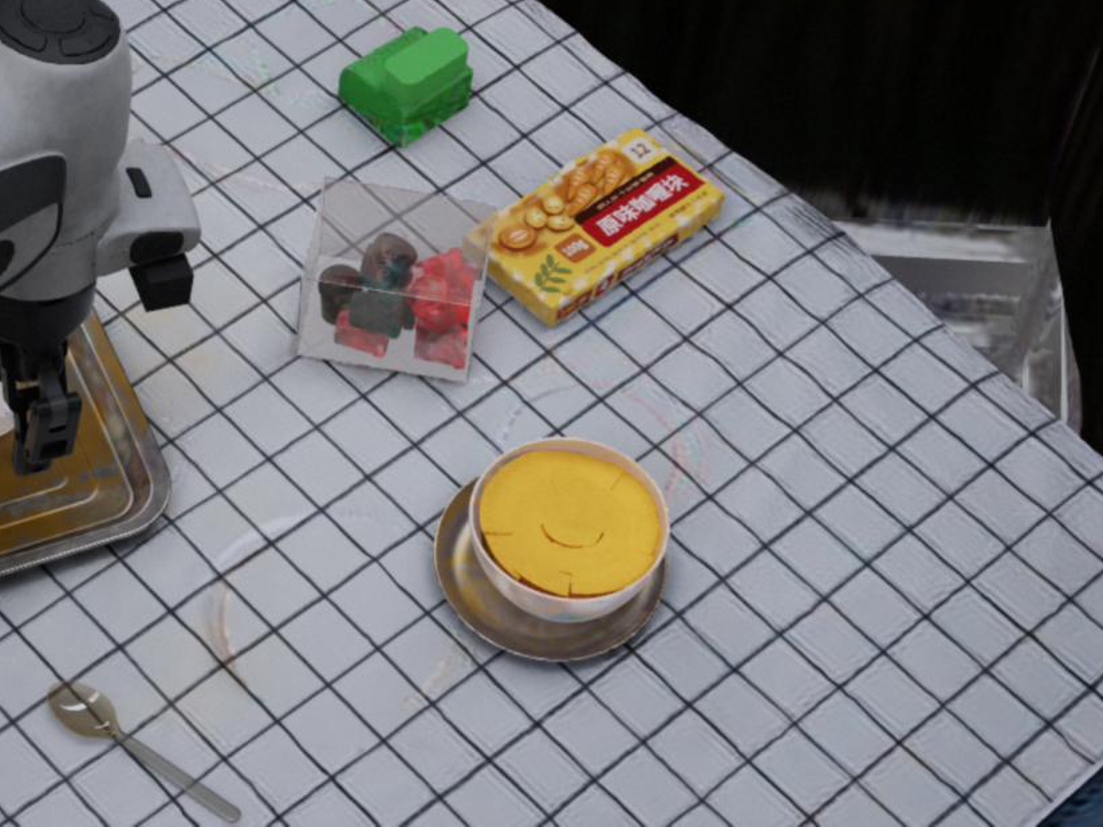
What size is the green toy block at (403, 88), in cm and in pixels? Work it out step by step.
Physical span ≈ 8.7 cm
Edges: (362, 115), (468, 47)
Apparent span = √((468 - 362)² + (115 - 47)²) = 126 px
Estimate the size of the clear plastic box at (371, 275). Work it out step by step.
Physical span ≈ 11.0 cm
Edges: (304, 264), (483, 294)
Apparent span = √((483 - 304)² + (294 - 264)²) = 181 px
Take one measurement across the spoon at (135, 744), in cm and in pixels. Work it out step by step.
Physical span ≈ 13.3 cm
Edges: (49, 687), (241, 815)
Apparent span = √((241 - 49)² + (815 - 687)²) = 231 px
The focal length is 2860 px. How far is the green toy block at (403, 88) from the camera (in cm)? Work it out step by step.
Depth = focal length × physical span / apparent span = 2860 × 8.7 / 126 = 197.5 cm
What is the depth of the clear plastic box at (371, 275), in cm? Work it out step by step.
Depth = focal length × physical span / apparent span = 2860 × 11.0 / 181 = 173.8 cm
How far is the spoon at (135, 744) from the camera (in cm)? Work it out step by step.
Depth = focal length × physical span / apparent span = 2860 × 13.3 / 231 = 164.7 cm
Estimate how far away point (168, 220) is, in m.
1.534
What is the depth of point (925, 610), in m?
1.710
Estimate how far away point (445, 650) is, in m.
1.664
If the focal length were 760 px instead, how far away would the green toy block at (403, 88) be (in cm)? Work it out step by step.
Depth = focal length × physical span / apparent span = 760 × 8.7 / 126 = 52.5 cm
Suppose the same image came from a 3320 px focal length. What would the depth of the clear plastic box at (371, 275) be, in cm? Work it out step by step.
Depth = focal length × physical span / apparent span = 3320 × 11.0 / 181 = 201.8 cm
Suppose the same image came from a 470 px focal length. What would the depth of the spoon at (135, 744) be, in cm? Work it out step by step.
Depth = focal length × physical span / apparent span = 470 × 13.3 / 231 = 27.1 cm
